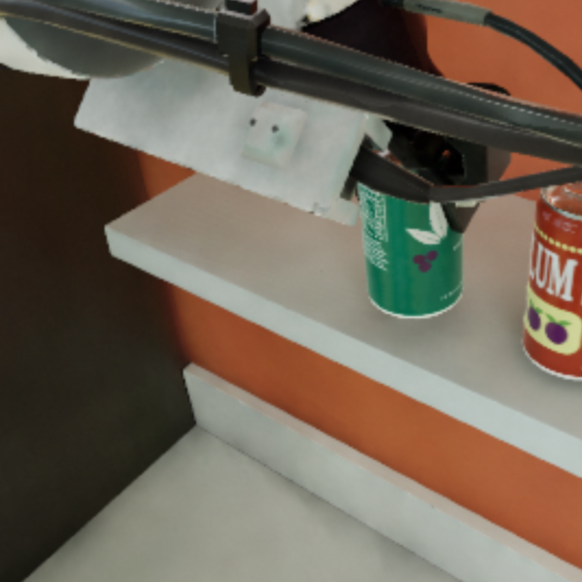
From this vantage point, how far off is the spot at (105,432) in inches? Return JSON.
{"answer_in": 40.7}
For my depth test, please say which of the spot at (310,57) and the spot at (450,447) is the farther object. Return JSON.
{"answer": "spot at (450,447)"}
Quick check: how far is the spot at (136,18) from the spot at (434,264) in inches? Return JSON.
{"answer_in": 13.3}
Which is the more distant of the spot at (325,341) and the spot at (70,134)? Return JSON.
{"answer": "spot at (70,134)"}
